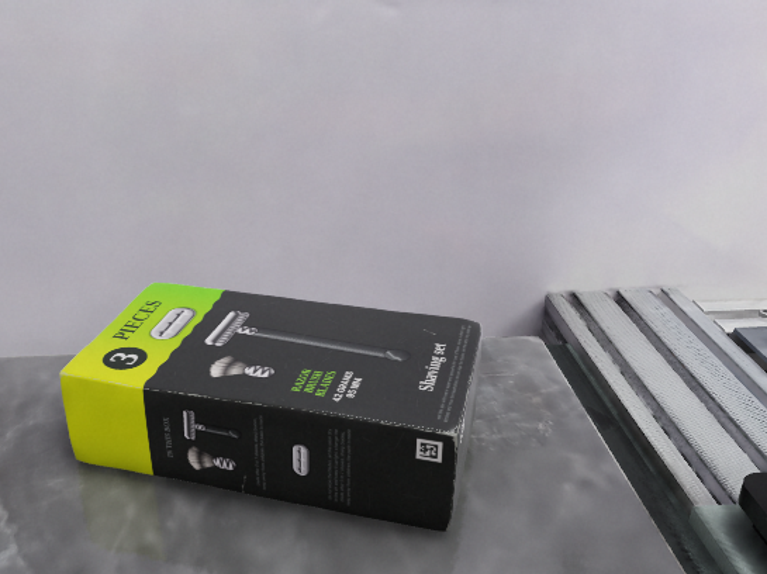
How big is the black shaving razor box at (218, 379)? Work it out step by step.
Real span ≈ 18.3 cm
Edge pixels: (77, 353), (471, 428)
Apparent span = √((471 - 77)² + (428 - 353)²) = 401 px
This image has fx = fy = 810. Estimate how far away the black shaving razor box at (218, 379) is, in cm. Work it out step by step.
Depth = focal length · real span / apparent span = 810 · 18.3 / 401 = 37.0 cm
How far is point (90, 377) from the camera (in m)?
0.361
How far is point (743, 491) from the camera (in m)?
0.333
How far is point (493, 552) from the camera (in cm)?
33.0
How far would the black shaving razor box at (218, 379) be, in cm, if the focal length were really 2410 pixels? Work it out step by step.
Depth = focal length · real span / apparent span = 2410 · 18.3 / 401 = 110.0 cm
